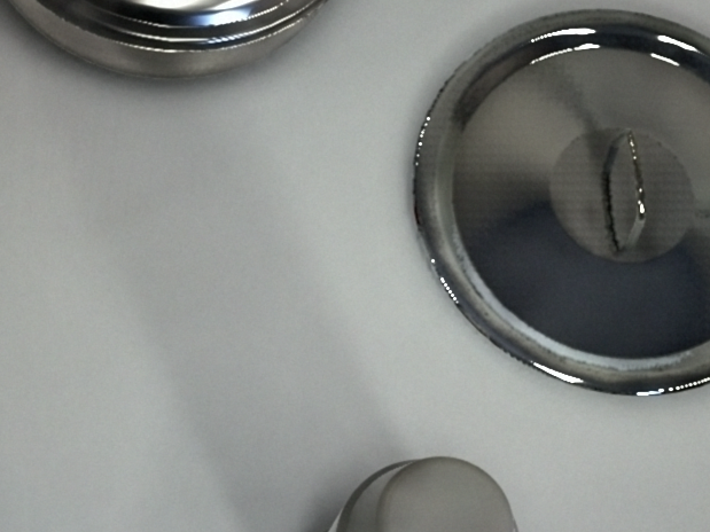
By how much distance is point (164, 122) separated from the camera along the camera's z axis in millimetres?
705

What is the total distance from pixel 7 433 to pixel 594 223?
0.15m

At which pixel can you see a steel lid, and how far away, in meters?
(638, 156), 0.699 meters

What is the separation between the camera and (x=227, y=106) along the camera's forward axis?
709 mm

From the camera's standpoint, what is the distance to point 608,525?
0.68 m

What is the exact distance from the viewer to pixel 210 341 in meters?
0.69

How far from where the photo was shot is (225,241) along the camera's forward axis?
696 mm

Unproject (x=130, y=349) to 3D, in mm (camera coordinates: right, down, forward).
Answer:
(-51, 19, 683)

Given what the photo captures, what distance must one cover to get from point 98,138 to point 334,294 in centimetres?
6.6

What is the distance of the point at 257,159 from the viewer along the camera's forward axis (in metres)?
0.70

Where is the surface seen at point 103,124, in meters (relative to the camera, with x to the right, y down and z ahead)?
(-0.059, -0.033, 0.703)

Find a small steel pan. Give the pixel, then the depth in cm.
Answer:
[156, 67], 69.8 cm

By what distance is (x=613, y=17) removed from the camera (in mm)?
730

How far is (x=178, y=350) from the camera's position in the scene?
684 millimetres

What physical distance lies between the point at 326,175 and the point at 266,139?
1.7 cm

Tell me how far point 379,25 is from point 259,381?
97mm
